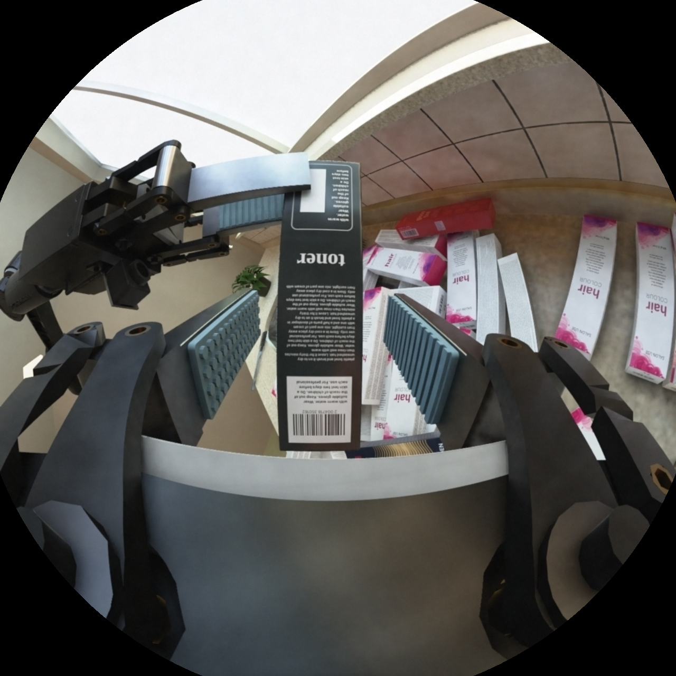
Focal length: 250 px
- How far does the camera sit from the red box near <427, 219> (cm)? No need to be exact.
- The depth is 33 cm.
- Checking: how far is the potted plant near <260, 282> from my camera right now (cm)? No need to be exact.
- About 112 cm from the camera.
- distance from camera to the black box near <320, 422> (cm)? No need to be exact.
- Roughly 11 cm.
